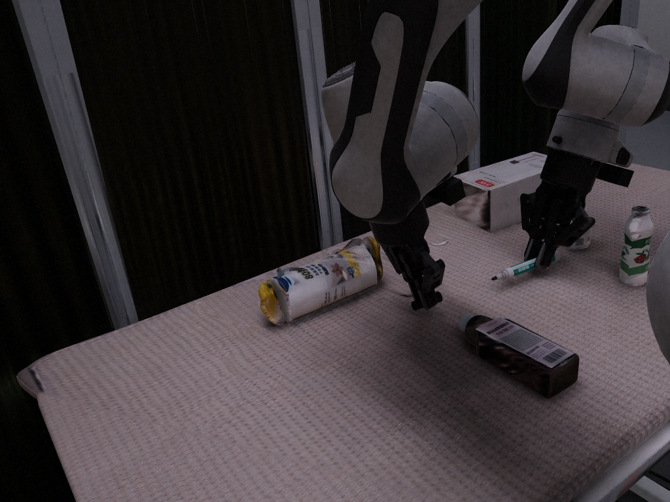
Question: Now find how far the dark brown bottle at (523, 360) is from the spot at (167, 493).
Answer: About 411 millimetres, straight-line.

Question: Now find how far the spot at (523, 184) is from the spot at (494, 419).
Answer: About 549 millimetres, straight-line.

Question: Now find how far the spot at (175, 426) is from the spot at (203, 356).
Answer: About 138 millimetres, straight-line.

